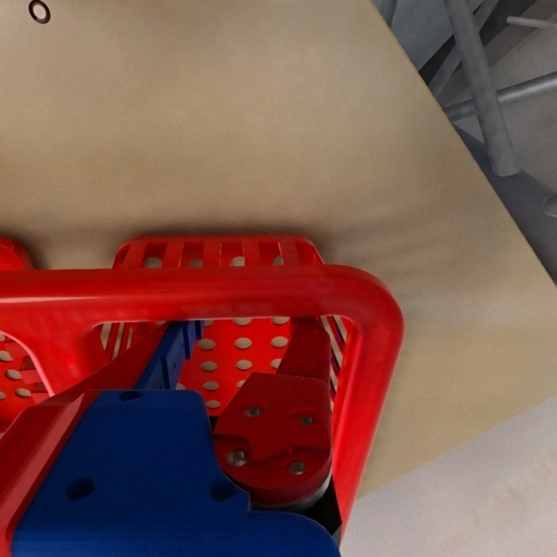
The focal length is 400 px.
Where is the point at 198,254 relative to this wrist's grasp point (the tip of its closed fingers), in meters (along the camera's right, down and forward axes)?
(-0.026, -0.024, 0.038)

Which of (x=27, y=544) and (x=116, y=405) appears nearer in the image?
(x=27, y=544)

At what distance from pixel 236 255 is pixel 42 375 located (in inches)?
3.67

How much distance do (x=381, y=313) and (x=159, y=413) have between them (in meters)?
0.083

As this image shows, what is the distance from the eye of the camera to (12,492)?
2.50 inches

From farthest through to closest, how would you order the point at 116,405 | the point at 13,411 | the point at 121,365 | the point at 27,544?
the point at 13,411 > the point at 121,365 > the point at 116,405 > the point at 27,544

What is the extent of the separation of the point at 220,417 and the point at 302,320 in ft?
0.220

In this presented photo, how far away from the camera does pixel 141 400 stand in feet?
0.250

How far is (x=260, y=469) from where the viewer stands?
6.3 cm

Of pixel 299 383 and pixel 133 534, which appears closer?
pixel 133 534

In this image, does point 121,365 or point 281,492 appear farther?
point 121,365

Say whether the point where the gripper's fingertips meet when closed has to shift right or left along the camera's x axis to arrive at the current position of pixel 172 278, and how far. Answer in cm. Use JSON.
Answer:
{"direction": "left", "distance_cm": 2.1}

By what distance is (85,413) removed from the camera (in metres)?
0.072

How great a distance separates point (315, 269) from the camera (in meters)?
0.129

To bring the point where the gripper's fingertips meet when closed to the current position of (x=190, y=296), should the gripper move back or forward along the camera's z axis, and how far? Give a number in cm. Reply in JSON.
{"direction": "back", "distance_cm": 3.0}

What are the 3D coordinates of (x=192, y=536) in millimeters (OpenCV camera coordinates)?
(-11, 34, 53)

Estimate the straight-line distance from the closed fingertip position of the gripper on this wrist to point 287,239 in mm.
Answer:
46

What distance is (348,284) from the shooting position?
0.415ft

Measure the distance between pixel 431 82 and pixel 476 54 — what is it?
21.3cm

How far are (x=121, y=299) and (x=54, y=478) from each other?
6.7 centimetres

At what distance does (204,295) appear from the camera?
123 millimetres

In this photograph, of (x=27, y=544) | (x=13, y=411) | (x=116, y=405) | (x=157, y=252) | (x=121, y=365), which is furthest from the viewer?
(x=13, y=411)

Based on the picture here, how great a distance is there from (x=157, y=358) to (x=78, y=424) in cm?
4.2

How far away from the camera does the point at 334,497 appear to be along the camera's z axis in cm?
6.8

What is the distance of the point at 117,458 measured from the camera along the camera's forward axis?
0.063m

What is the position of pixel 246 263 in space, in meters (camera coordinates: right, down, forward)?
(-0.013, -0.006, 0.161)

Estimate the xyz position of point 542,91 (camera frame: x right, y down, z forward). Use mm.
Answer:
(276, -196, 416)
